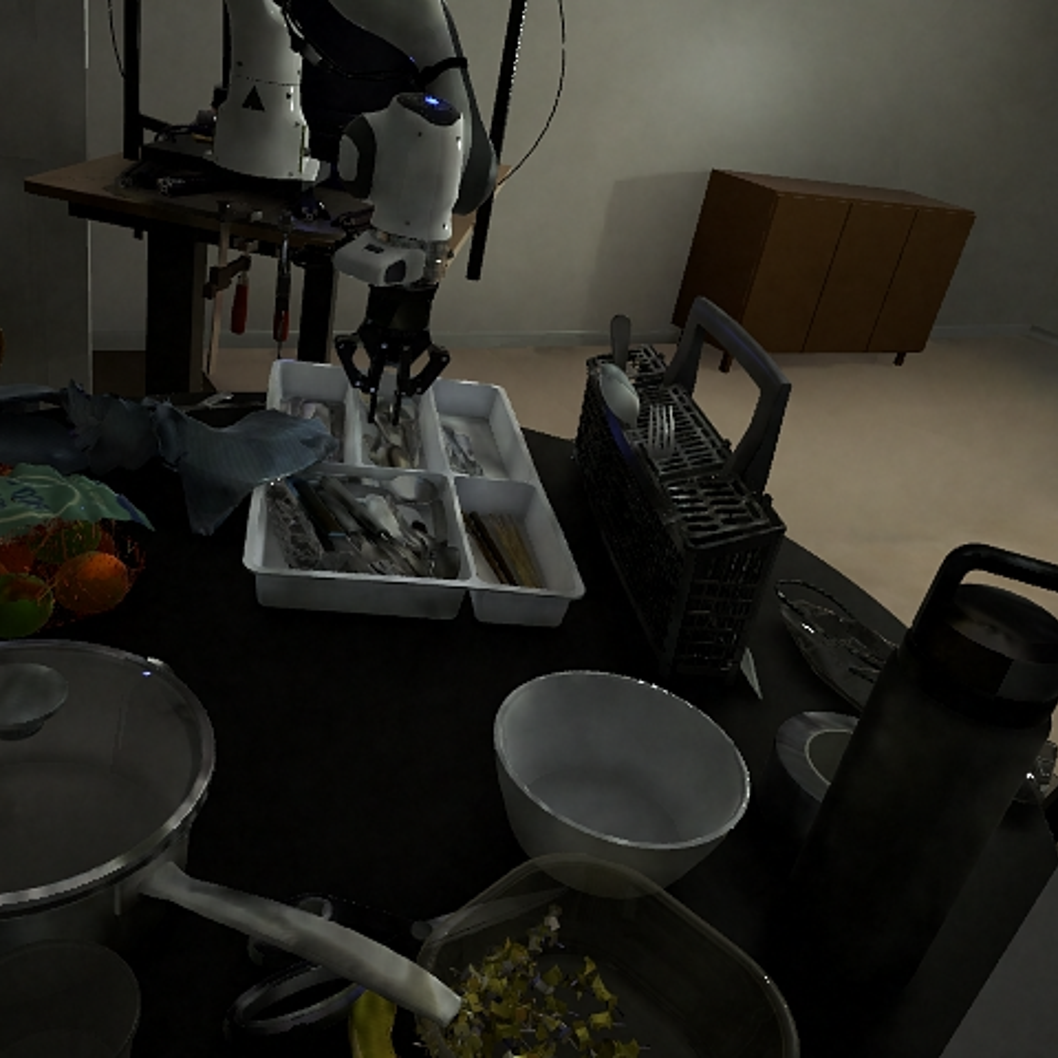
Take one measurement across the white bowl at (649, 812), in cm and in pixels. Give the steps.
Physical size ~ 15.5 cm
Edges: (496, 749), (746, 804)
Size in pixels = sqrt((746 - 496)**2 + (804 - 749)**2) = 256 px
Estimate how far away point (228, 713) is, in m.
0.712
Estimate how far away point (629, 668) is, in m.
0.848
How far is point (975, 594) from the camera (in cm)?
52.2
